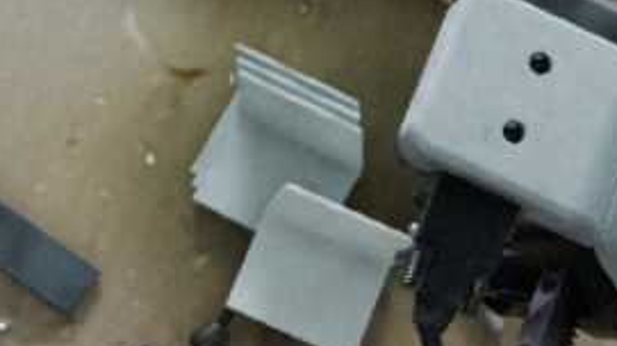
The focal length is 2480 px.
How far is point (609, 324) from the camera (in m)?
0.636
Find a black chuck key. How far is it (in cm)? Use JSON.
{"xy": [217, 340], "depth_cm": 74.8}
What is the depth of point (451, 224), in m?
0.598
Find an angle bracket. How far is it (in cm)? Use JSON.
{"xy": [281, 281], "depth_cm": 75.4}
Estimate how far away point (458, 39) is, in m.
0.602
